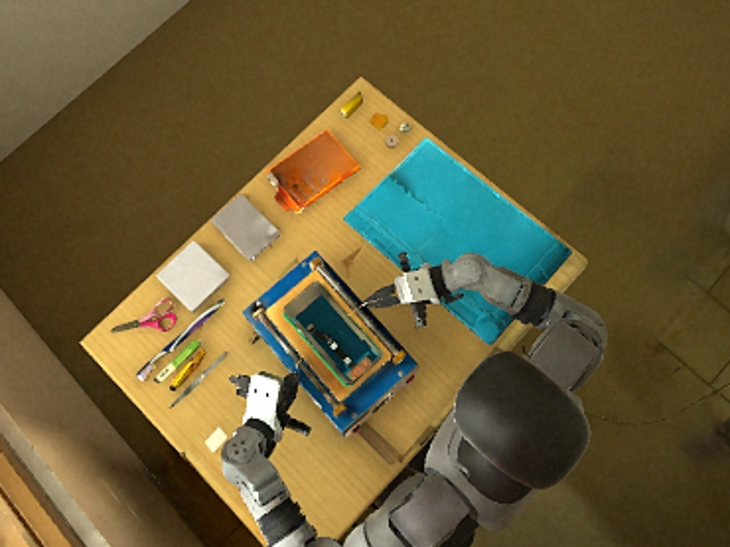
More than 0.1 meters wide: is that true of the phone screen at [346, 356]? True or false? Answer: false
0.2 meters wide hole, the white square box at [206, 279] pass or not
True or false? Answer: true
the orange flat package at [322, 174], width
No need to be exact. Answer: 0.1 meters
